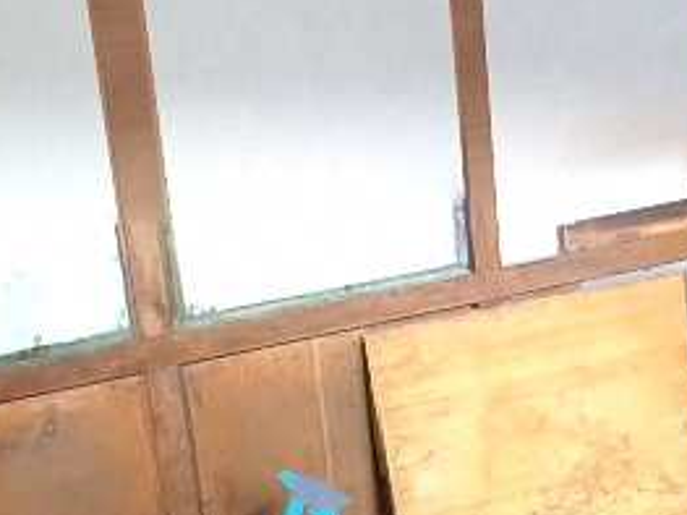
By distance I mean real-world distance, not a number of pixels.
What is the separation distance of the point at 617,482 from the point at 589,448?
2.21 inches

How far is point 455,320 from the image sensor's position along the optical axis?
67.36 inches

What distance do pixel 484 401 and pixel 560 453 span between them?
4.50 inches

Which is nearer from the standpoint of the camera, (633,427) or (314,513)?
(314,513)

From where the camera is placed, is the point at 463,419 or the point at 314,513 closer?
the point at 314,513

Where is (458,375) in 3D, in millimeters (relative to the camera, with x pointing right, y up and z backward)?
(130, -133, -1714)

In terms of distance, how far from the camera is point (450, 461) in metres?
1.715

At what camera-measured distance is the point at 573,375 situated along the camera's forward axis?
69.11 inches

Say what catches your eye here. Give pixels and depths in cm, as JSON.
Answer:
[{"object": "large wooden board", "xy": [521, 398], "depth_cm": 173.7}]

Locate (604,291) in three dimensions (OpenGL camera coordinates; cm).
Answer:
(30.3, -4.0, -176.3)

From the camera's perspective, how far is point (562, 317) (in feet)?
5.738

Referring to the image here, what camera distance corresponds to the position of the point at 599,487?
69.68 inches

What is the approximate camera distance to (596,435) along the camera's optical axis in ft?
5.796

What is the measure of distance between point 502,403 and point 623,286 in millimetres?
200

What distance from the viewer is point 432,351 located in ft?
5.591

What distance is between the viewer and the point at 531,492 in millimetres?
1745

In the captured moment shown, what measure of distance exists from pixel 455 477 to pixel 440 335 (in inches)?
6.37
